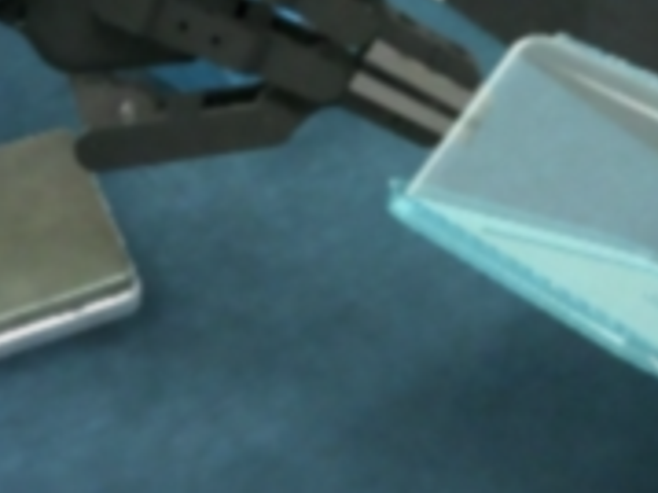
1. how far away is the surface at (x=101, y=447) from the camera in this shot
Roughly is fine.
0.52m
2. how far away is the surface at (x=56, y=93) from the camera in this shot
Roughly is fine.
0.67m
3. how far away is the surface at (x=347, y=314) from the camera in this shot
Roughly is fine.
0.55m
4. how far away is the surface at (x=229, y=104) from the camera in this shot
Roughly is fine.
0.44m
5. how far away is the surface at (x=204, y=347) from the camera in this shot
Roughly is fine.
0.55m
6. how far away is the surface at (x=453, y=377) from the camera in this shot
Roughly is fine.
0.52m
